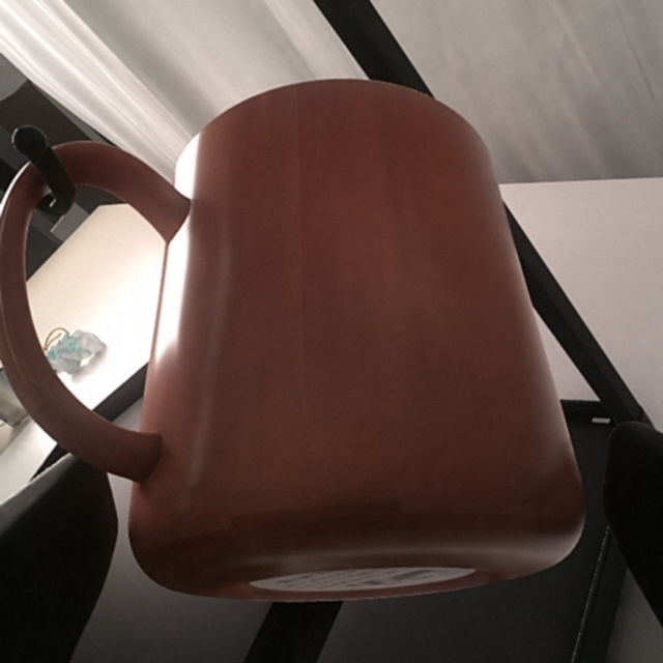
> Of point (658, 263) and point (574, 553), which is a longer way from the camera?
point (658, 263)
> Give me the direct distance from point (424, 270) to point (44, 415). A rough figure will do. Say it as you would aloud.
six centimetres
> Give an estimate of the distance between point (376, 387) and point (574, 553). A rough figure will do. Say it as you would aloud.
twenty-four centimetres
> Say which is more distant from the camera: point (472, 522) or point (623, 219).
point (623, 219)
> What depth would a depth sensor at the camera report for point (44, 415)? A rough figure will do. Say it as you would aloud.
nine centimetres
> Check: point (376, 387) nearer than 5 centimetres to camera? (yes/no)
no
> What distance separates point (424, 270) from the camera? A rough figure will do. Say it as you would aloud.
ten centimetres
> From point (623, 219), how far is point (658, 263)? A rough figure will do. Say it as you would aloud.
six centimetres
